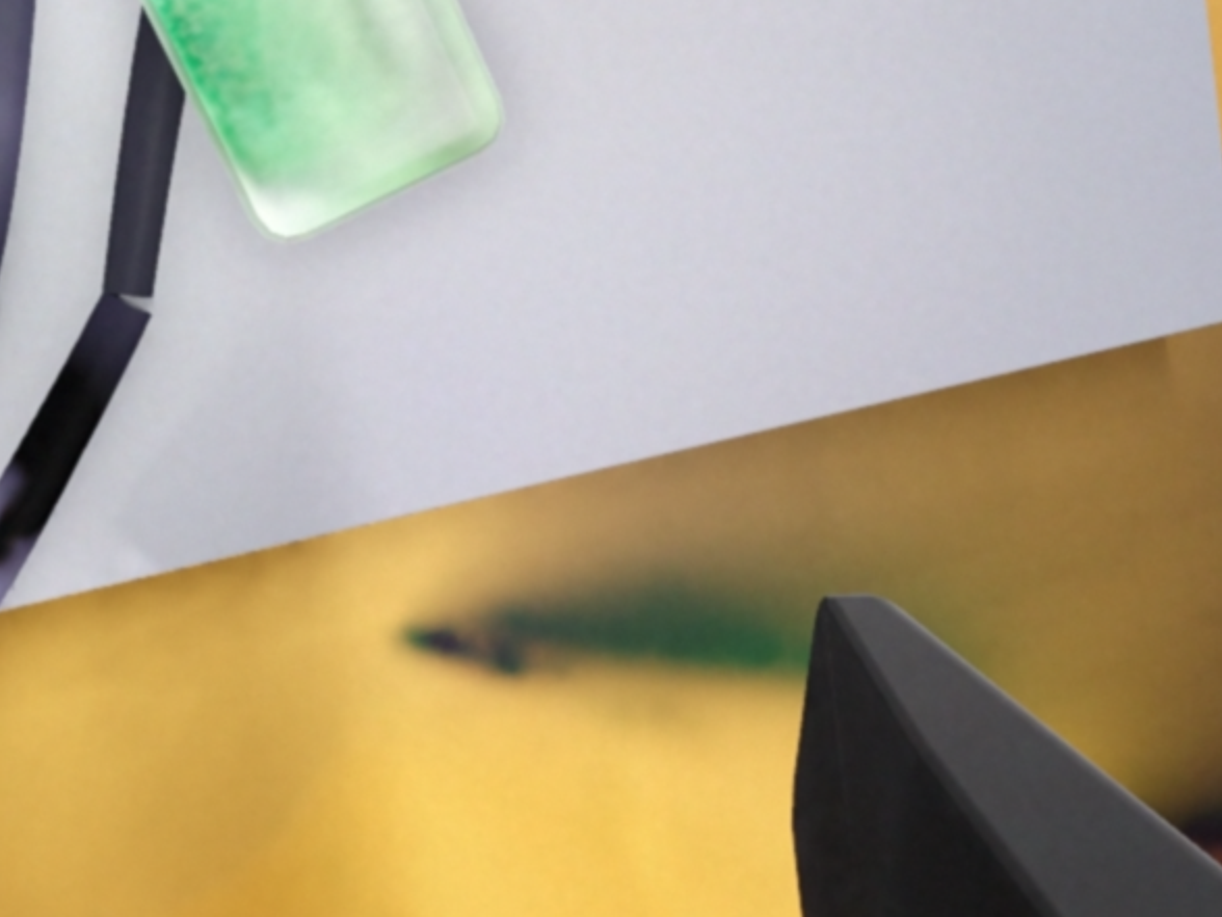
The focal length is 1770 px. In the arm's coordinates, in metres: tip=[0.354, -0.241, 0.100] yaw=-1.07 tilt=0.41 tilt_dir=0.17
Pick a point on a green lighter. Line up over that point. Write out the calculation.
Green lighter: at (333, 94)
Going straight down, the gripper lands at: (245, 352)
Offset right in the image ≈ 0.009 m
Offset up in the image ≈ 0.026 m
Image right, in the arm's axes = (cos(yaw), sin(yaw)) = (cos(-1.07), sin(-1.07)) = (0.480, -0.877)
Image up, in the arm's axes = (-sin(yaw), cos(yaw)) = (0.877, 0.480)
Move = offset right * image right + offset up * image up = 0.009 * (0.480, -0.877) + 0.026 * (0.877, 0.480) = (0.027, 0.005) m
Goal = tip + move = (0.354, -0.241) + (0.027, 0.005) = (0.381, -0.236) m
Distance to move = sqrt(0.027^2 + 0.005^2) = 0.027 m
Lined up before the move (within 0.02 m)? 0.027 >= 0.02, so no
